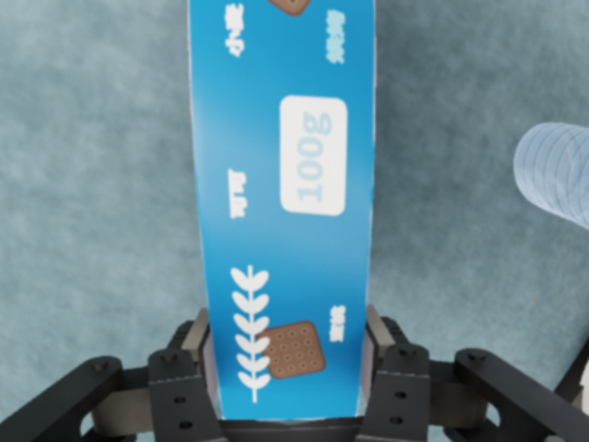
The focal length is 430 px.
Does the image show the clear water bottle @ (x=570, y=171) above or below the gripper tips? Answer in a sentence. In the image, the clear water bottle @ (x=570, y=171) is above the gripper tips.
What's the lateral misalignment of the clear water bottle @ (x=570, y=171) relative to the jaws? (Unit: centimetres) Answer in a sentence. Taken left-right from the claw, the clear water bottle @ (x=570, y=171) is located 14.4 cm right.
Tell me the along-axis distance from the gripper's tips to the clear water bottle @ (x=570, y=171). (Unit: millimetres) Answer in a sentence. Counting only the direction the gripper points, the clear water bottle @ (x=570, y=171) is ahead of the jaw tips by 45 mm.
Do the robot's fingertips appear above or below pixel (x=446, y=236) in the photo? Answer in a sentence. In the photo, the robot's fingertips are below pixel (x=446, y=236).
